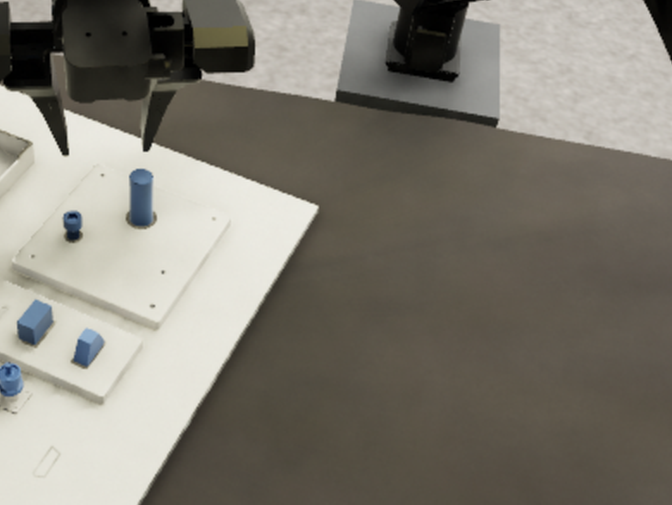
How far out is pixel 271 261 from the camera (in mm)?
745

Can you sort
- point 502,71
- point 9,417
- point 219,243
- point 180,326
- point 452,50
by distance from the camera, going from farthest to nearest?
point 502,71 > point 452,50 > point 219,243 > point 180,326 > point 9,417

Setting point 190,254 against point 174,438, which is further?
point 190,254

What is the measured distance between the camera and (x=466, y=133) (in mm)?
877

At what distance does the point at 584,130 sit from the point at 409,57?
130.6 centimetres

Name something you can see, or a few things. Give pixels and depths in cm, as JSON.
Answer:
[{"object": "blue cylindrical peg", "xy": [143, 211], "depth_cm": 72.8}]

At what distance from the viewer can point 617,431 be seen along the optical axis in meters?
0.695

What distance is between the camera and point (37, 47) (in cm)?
63.4

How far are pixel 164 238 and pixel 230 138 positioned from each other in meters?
0.133

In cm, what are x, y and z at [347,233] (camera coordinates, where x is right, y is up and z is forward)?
(0.8, 1.4, 78.1)

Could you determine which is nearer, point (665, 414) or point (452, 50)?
point (665, 414)

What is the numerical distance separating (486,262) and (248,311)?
18.4 cm

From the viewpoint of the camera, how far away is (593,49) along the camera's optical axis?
2.331 m

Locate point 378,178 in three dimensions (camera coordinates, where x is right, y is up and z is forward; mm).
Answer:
(33, 58, 826)

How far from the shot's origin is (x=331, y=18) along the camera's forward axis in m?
2.282

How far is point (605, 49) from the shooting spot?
2.337 meters

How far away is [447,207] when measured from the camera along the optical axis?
81.4 cm

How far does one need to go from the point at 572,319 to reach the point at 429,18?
287mm
